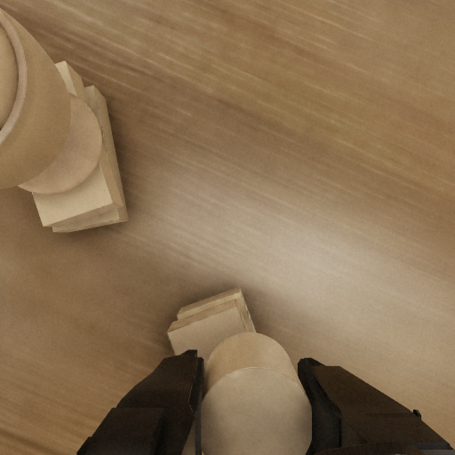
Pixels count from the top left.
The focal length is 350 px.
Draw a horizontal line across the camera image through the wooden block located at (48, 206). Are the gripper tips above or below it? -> below
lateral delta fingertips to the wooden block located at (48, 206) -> left 3.1 inches
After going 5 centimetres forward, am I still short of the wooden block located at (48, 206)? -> nope
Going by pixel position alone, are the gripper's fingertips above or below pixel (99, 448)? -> above
